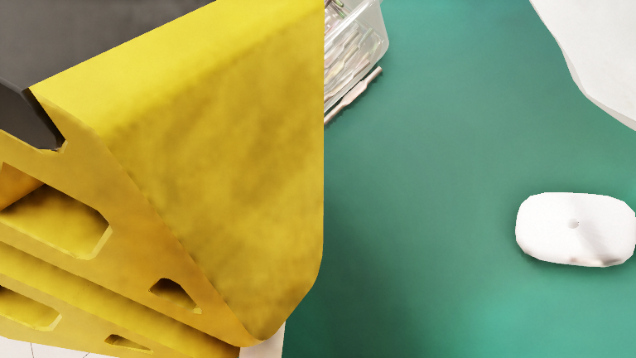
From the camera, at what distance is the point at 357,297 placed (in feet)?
0.67

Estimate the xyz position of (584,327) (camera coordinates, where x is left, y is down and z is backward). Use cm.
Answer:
(-8.1, 4.5, -16.7)

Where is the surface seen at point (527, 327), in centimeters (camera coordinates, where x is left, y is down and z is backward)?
(-6.7, 4.7, -17.4)

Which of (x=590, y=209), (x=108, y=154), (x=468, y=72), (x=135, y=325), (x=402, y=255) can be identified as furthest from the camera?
(x=468, y=72)

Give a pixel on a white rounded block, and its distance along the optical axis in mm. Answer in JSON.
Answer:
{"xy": [551, 235], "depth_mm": 171}

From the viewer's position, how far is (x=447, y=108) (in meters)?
0.22

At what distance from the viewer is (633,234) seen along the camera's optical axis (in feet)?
0.53

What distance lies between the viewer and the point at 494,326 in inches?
7.03

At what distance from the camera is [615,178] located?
0.594 feet

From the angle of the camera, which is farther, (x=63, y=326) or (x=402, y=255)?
(x=402, y=255)

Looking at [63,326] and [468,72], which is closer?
[63,326]

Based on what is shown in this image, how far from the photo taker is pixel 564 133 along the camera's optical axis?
0.20m

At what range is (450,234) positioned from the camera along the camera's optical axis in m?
0.20

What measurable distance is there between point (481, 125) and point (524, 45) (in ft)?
0.13

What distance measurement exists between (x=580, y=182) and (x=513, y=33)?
0.07 metres

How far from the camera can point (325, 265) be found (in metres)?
0.22

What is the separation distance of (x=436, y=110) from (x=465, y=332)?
0.293ft

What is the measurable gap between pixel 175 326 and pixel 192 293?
0.058 ft
